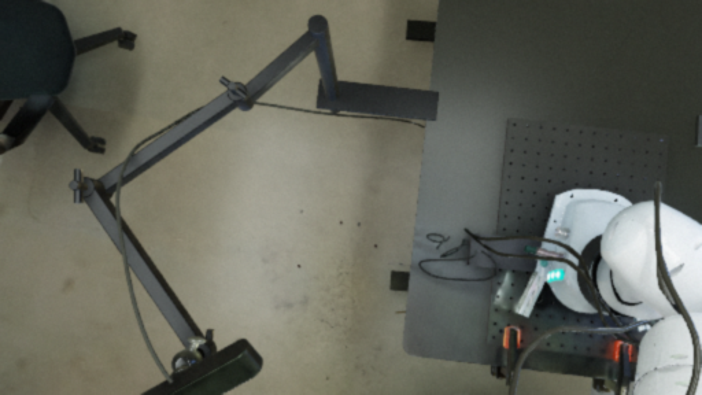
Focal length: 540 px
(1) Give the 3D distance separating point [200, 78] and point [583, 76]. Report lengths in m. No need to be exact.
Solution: 1.3m
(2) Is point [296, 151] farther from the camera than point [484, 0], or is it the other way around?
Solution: point [296, 151]
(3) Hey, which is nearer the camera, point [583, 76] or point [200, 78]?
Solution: point [583, 76]
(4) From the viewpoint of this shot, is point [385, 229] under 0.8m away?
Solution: no
